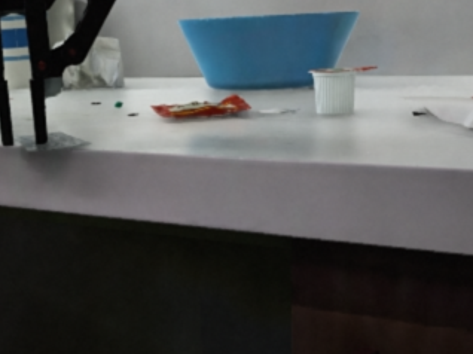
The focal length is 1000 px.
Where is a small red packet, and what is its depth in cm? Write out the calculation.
Pixel: (234, 104)
Endpoints: (157, 114), (246, 102)
Size in the image = sqrt((246 - 157)^2 + (114 - 102)^2) = 90 px
Real size ≈ 6.8 cm
Distance = focal length * real size / size in the image = 1000 * 6.8 / 90 = 75.6 cm
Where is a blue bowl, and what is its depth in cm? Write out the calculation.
Pixel: (250, 61)
Endpoints: (193, 56), (343, 48)
Size in the image = sqrt((343 - 193)^2 + (56 - 48)^2) = 150 px
Real size ≈ 14.1 cm
Distance = focal length * real size / size in the image = 1000 * 14.1 / 150 = 94.0 cm
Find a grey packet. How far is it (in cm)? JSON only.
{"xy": [57, 137], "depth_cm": 61.6}
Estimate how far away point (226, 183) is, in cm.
51.4
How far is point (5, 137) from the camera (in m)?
0.583
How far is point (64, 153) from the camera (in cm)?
58.0
